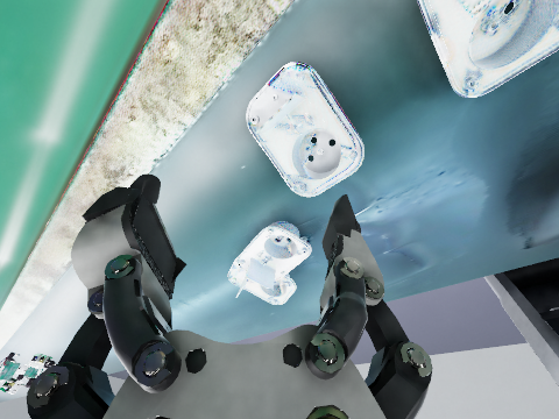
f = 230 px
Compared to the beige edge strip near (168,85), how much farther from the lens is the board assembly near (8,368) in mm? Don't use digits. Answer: Five hundred forty-two millimetres
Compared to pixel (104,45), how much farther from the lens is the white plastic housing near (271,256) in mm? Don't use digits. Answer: One hundred millimetres
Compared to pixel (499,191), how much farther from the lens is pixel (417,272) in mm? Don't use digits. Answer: Eighty-four millimetres
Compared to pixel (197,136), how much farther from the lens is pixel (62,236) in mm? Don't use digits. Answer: Ninety-two millimetres
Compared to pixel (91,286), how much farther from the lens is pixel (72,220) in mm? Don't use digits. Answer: One hundred sixty-nine millimetres
